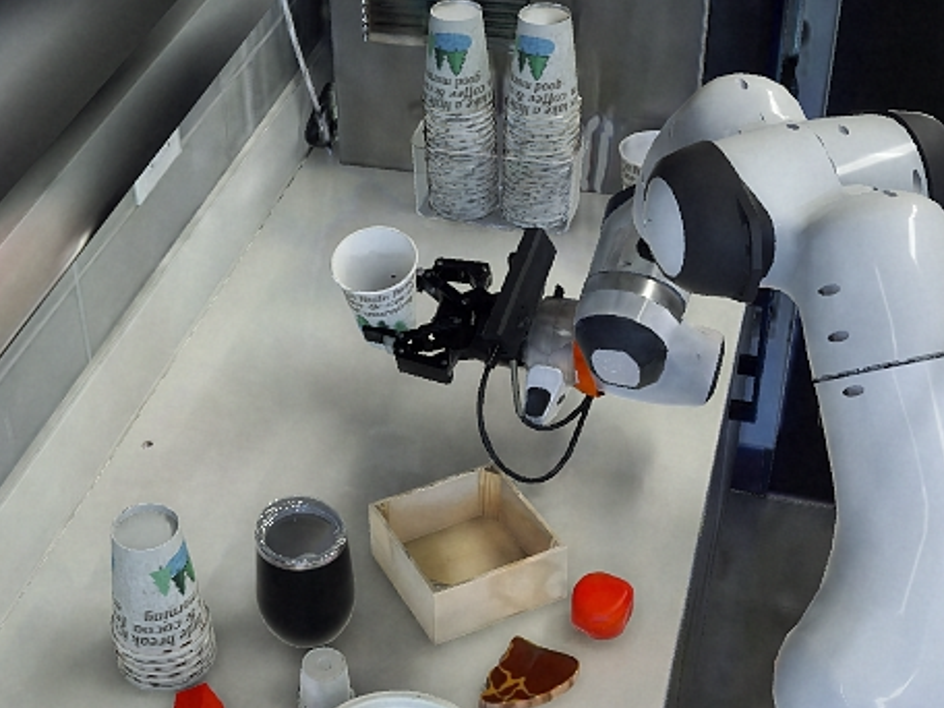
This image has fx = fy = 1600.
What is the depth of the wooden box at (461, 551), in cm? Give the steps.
Physical size ≈ 15.3 cm
Edges: (389, 579), (545, 521)
Size in the image = sqrt((545 - 389)^2 + (579 - 521)^2) = 166 px
Distance from the camera = focal length * physical size / size in the image = 1600 * 15.3 / 166 = 147.5 cm
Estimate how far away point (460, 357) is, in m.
1.61
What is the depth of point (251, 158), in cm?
196.8
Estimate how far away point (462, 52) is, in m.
1.85
